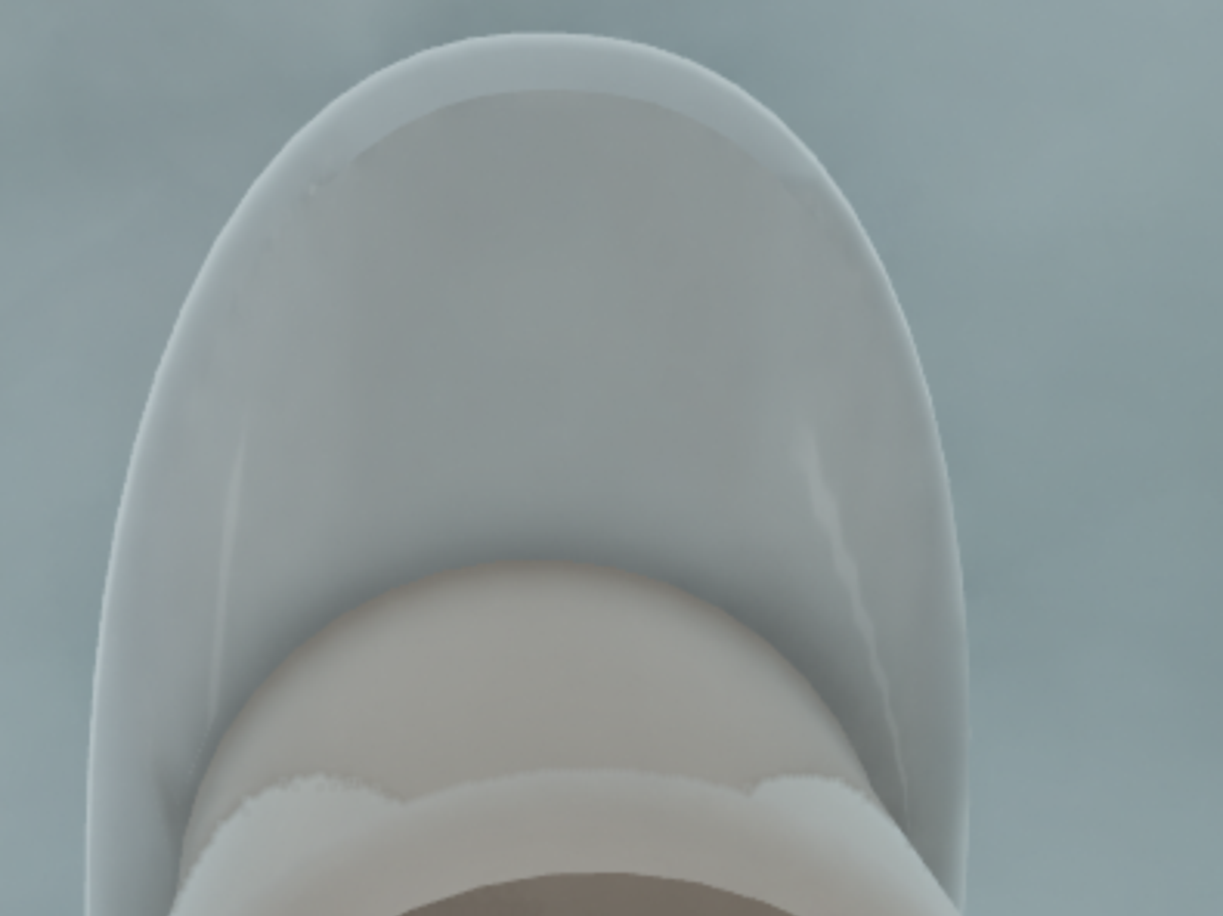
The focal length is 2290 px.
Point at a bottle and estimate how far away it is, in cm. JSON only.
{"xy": [469, 298], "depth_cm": 9.5}
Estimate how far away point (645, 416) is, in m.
0.10
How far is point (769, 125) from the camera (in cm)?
9.8
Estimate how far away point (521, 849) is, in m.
0.06
